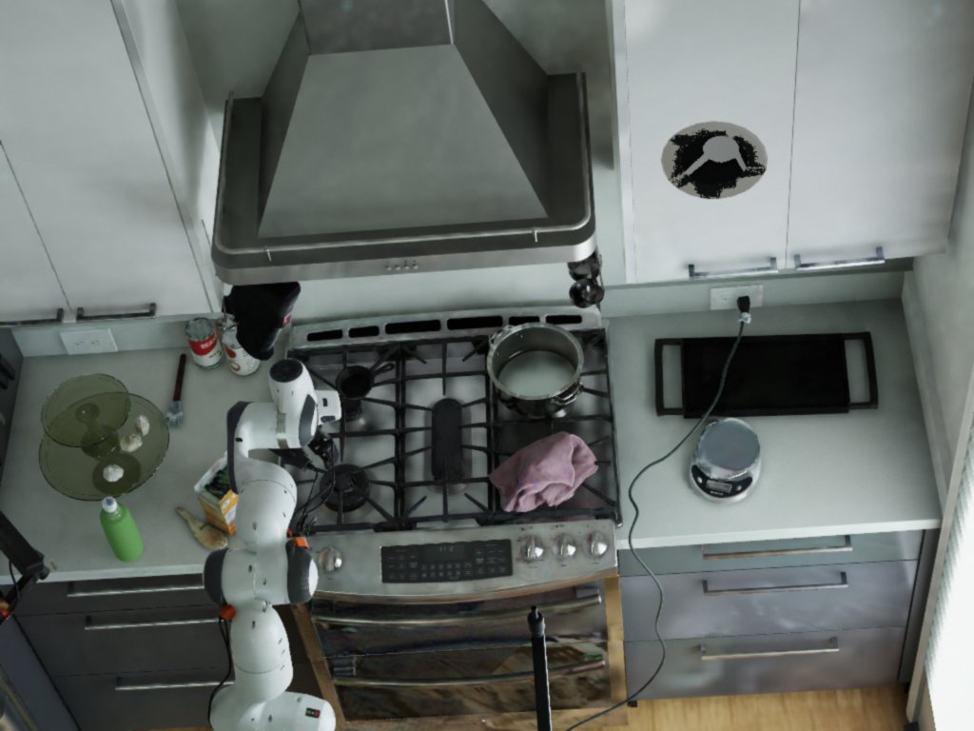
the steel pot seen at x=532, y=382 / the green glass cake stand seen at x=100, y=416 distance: 100 cm
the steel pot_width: 22 cm
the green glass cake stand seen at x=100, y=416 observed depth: 425 cm
